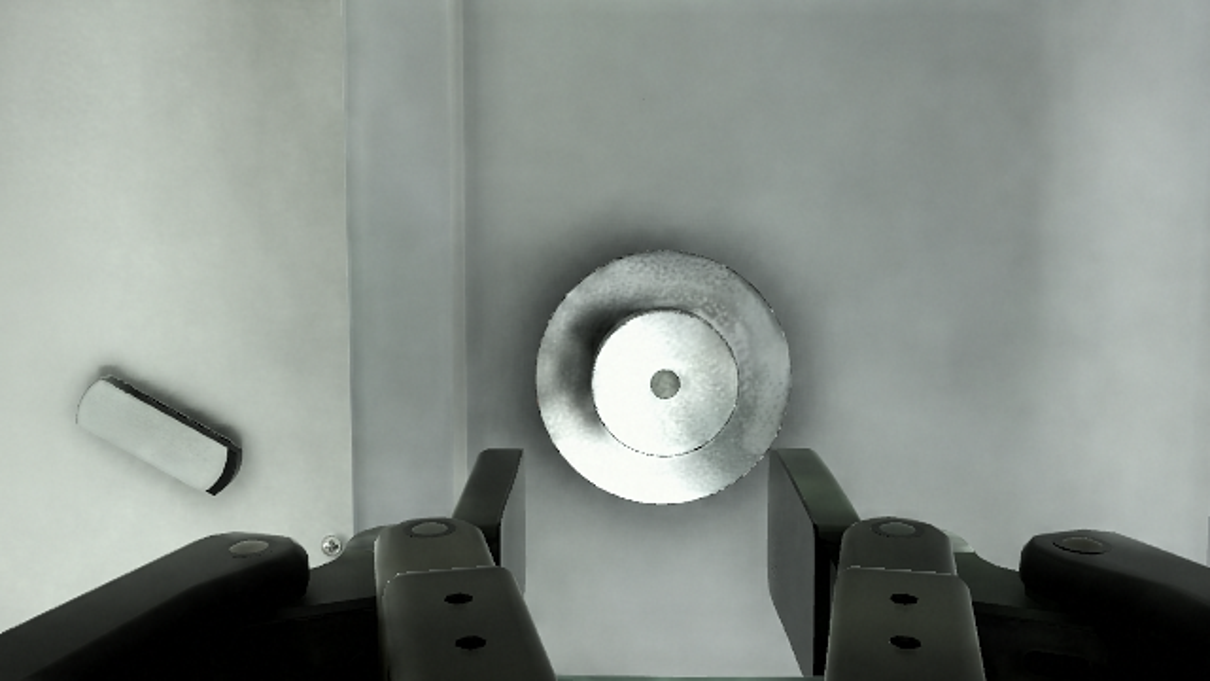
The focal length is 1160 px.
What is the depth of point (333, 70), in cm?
37.4
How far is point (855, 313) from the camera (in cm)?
21.0
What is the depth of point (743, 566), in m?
0.215
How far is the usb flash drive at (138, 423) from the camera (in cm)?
36.9
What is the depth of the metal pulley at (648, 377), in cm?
19.9
